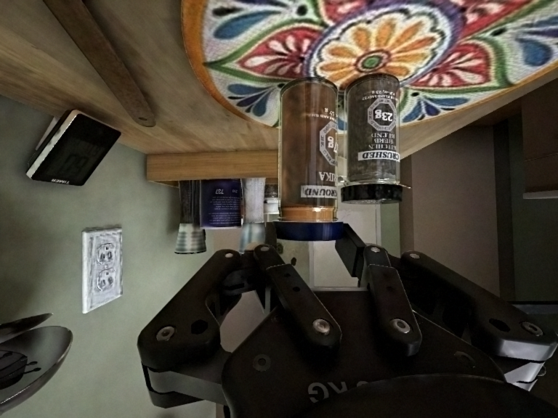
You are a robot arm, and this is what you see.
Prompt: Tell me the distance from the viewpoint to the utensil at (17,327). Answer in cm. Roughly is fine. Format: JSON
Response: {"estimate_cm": 18}

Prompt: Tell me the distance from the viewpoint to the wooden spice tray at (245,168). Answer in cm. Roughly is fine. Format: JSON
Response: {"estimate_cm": 43}

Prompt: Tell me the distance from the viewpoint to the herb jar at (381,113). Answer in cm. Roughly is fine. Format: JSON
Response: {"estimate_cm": 18}

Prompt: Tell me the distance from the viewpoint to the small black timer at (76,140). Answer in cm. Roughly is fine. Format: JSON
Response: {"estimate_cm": 25}

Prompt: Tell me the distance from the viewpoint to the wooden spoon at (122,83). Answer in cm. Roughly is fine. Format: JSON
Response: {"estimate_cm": 19}

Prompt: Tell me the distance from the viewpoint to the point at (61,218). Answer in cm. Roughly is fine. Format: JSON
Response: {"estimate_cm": 29}

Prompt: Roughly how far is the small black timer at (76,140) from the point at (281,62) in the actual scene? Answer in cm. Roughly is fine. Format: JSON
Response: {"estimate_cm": 25}

